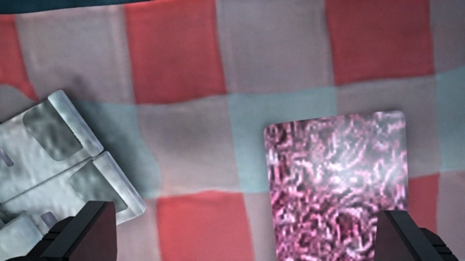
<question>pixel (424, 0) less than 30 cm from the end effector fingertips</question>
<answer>Yes</answer>
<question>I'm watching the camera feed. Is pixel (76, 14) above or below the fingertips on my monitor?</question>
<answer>Above</answer>
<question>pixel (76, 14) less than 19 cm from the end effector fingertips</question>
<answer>Yes</answer>
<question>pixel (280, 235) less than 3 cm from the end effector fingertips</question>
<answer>No</answer>
